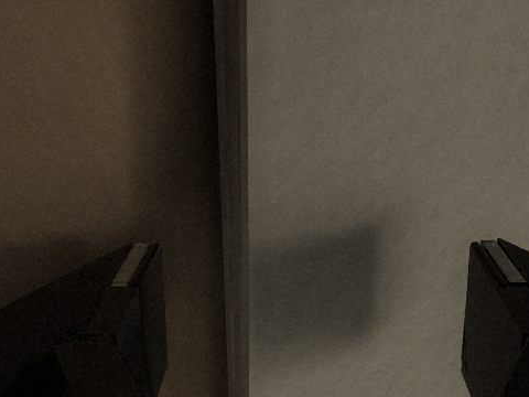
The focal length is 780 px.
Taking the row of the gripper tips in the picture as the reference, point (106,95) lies above it.
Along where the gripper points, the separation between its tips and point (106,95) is 0.8 cm.
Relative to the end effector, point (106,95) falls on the left.
